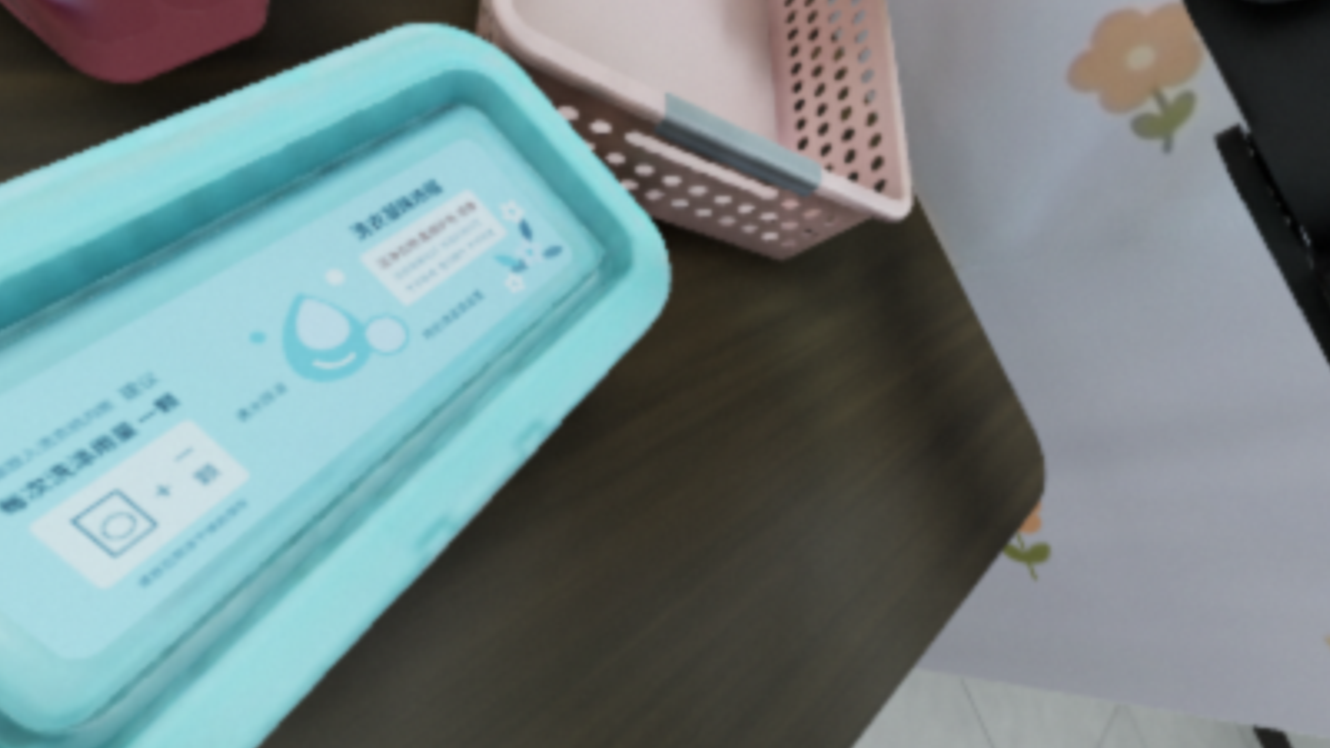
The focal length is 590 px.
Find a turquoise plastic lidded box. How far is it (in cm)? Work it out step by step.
Location: (98, 334)
Opposite edges: (83, 153), (299, 698)
Span in pixels = sqrt((299 - 83)^2 + (698 - 153)^2) = 586 px
Physical span: about 10.8 cm
Depth = focal length * physical span / span in pixels = 590 * 10.8 / 586 = 10.9 cm
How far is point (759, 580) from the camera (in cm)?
28.6
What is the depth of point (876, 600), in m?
0.322
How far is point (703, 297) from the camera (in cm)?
31.7
